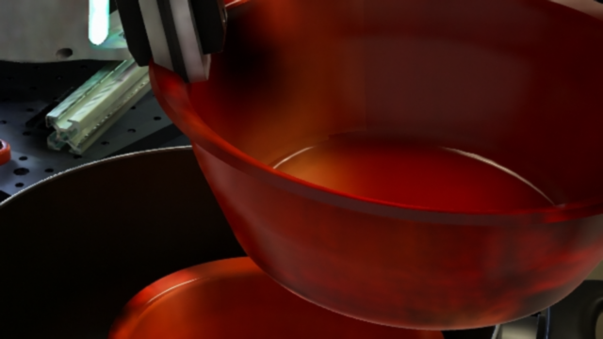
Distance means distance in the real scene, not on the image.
How far is it from pixel [588, 248] over to pixel [46, 300]? Roughly is fine.
Roughly 41 cm in a straight line.

distance from camera to pixel [588, 248]? Roughly is fine.
I'd say 37 cm.

For pixel [46, 300] and pixel [538, 66], which is farther from the camera?
Pixel [46, 300] is further.

distance from camera to pixel [485, 137]? Roughly is fine.
Depth: 47 cm.

In this image, which is closer: pixel [21, 137] or pixel [390, 197]?
Pixel [390, 197] is closest.

I'd like to know the distance between pixel [390, 197] and pixel [21, 137]. Roughly is fine.
The distance is about 59 cm.

Measure pixel [482, 37] to pixel [538, 66], straight line. Roughly is fine.
About 2 cm apart.

